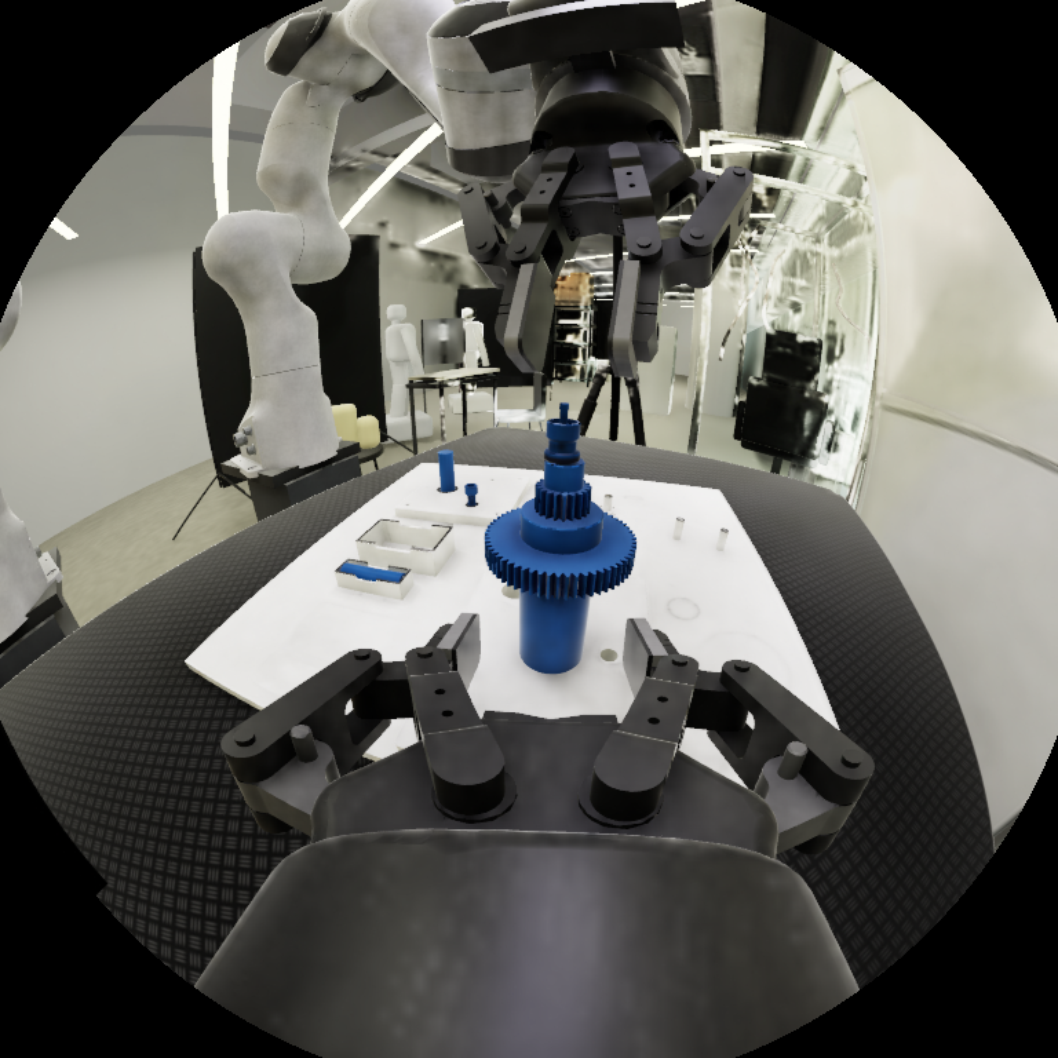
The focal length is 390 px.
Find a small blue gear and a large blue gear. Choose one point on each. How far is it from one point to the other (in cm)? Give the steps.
Small blue gear: at (559, 492), depth ≈ 14.3 cm
Large blue gear: at (531, 562), depth ≈ 13.9 cm
Gap across the image ≈ 2.8 cm
Depth gap = 14.3 - 13.9 = 0.4 cm
Total distance = √(gap across the image² + depth gap²) = √(2.8² + 0.4²) = 2.8 cm
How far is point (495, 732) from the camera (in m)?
0.076
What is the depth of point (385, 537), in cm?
31.4
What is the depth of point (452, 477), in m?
0.387
